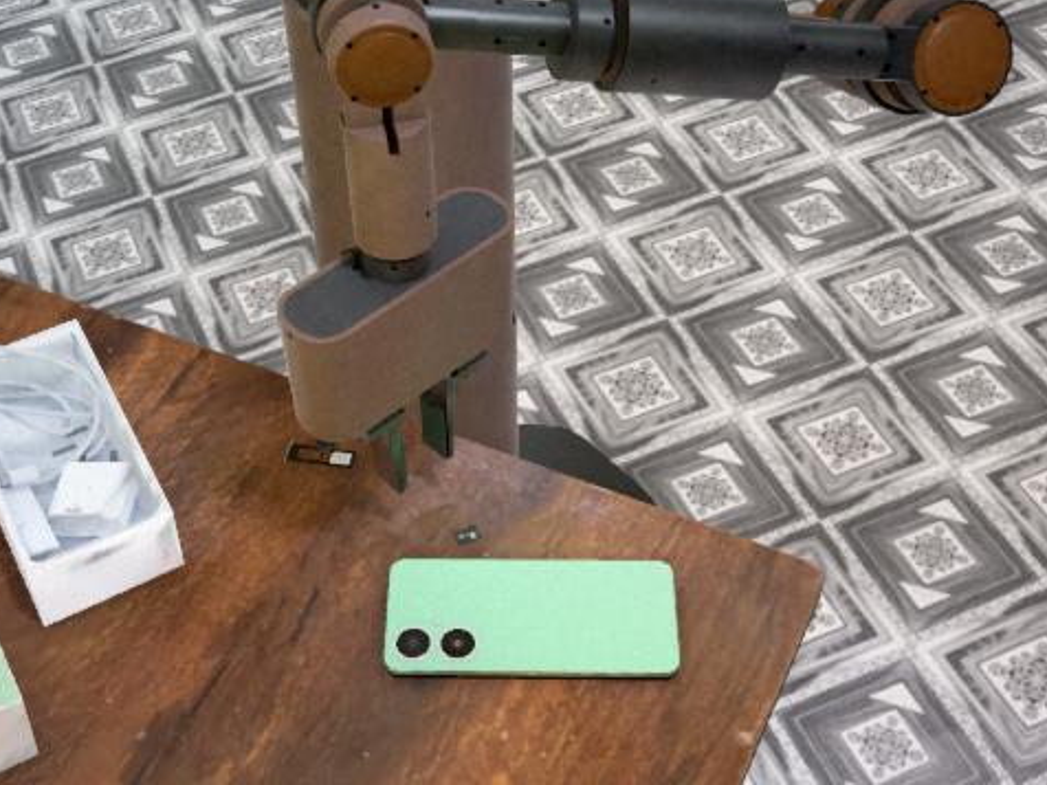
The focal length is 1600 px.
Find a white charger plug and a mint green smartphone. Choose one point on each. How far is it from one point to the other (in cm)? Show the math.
White charger plug: at (108, 493), depth ≈ 97.3 cm
Mint green smartphone: at (469, 643), depth ≈ 91.3 cm
Offset across the image ≈ 23.2 cm
Depth offset = 97.3 − 91.3 = 6.0 cm
Total distance = √(offset across the image² + depth offset²) = √(23.2² + 6.0²) = 24.0 cm
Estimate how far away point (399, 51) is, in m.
0.744
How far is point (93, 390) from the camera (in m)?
1.018
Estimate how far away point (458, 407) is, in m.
1.445
